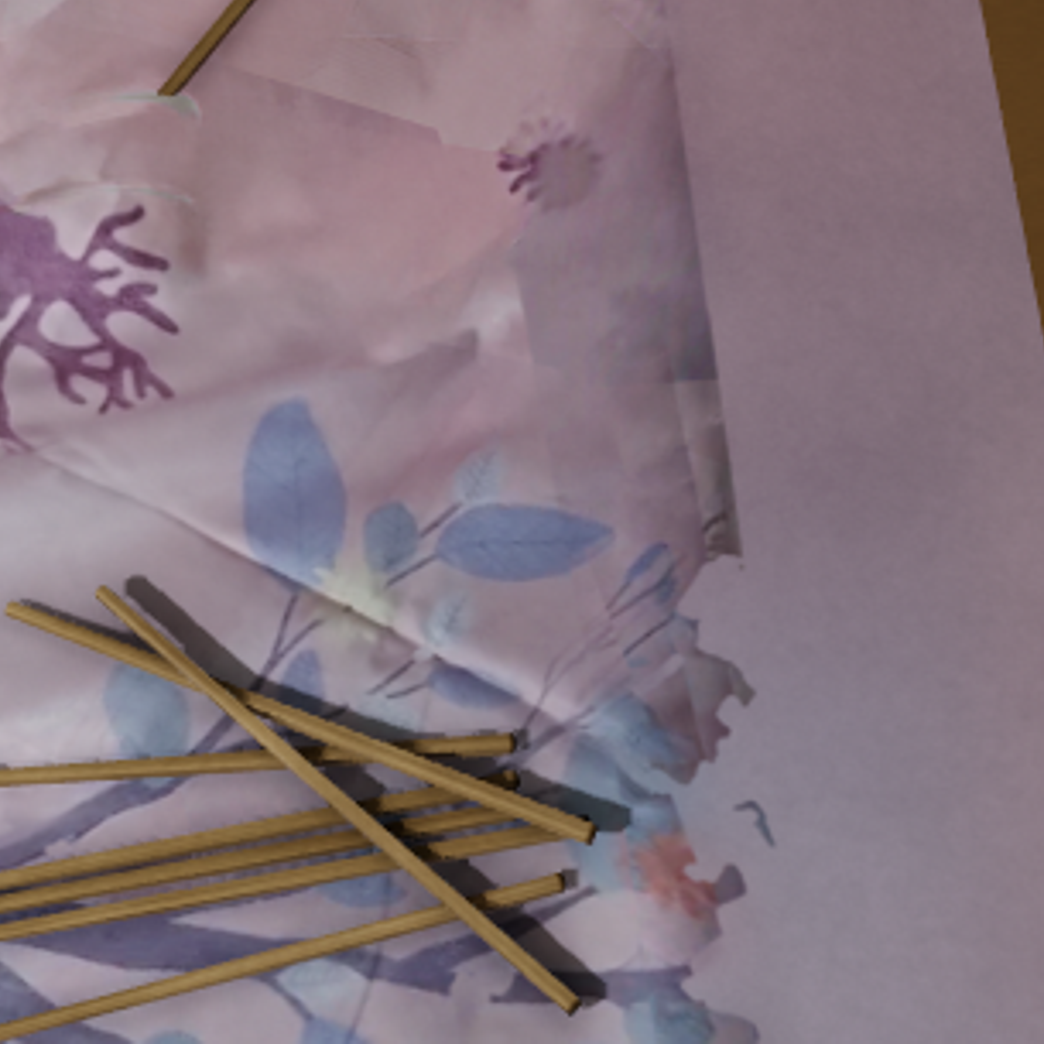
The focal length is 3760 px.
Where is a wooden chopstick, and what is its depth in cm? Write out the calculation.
Pixel: (587, 836)
Opposite edges: (229, 694), (595, 836)
Apparent size = sqrt((595 - 229)^2 + (836 - 694)^2) = 393 px
Real size ≈ 12.7 cm
Distance from the camera = focal length * real size / apparent size = 3760 * 12.7 / 393 = 121.5 cm
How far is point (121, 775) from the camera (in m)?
1.227
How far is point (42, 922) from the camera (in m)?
1.203
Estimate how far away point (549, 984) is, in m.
1.185
